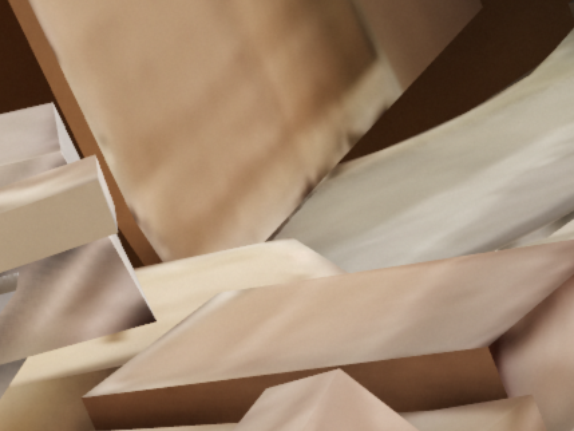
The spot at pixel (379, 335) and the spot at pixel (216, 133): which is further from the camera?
The spot at pixel (216, 133).
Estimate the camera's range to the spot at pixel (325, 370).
Depth: 28.5 centimeters.
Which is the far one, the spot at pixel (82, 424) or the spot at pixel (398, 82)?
It would be the spot at pixel (398, 82).
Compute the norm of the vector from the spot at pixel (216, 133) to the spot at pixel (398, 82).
About 9.2 centimeters apart.
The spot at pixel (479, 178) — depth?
It's roughly 40.7 centimeters from the lens.
